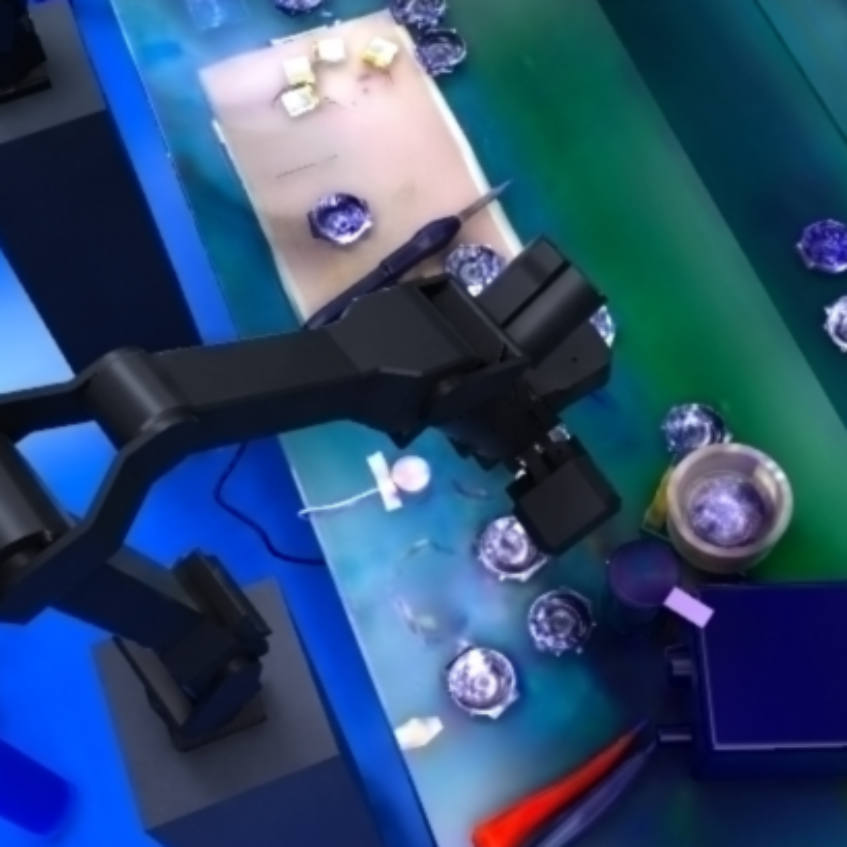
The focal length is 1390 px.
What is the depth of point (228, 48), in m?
1.218
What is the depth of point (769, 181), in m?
1.140
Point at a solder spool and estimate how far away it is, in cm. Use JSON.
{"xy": [638, 587], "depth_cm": 92.7}
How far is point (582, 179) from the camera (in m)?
1.144
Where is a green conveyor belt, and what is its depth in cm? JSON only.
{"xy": [758, 174], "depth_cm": 114.3}
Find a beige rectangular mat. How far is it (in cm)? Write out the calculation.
Location: (415, 139)
Endpoints: (244, 201), (449, 107)
Size in the image = √((449 − 244)² + (201 − 107)²) = 226 px
Real size ≈ 19.1 cm
Distance = focal length × real size ÷ size in the image = 1390 × 19.1 ÷ 226 = 117.5 cm
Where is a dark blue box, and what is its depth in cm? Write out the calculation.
Location: (742, 684)
Endpoints: (776, 582), (782, 778)
Size in the image = √((782 − 776)² + (778 − 582)²) = 196 px
Real size ≈ 13.0 cm
Distance = focal length × real size ÷ size in the image = 1390 × 13.0 ÷ 196 = 92.2 cm
